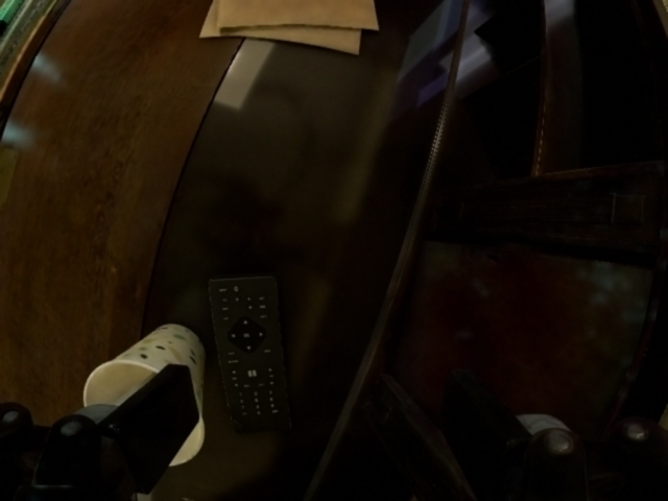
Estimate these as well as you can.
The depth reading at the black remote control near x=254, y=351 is 241 millimeters.
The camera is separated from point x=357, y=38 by 260 millimeters.
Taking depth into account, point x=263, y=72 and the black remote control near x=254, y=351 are 257 millimeters apart.
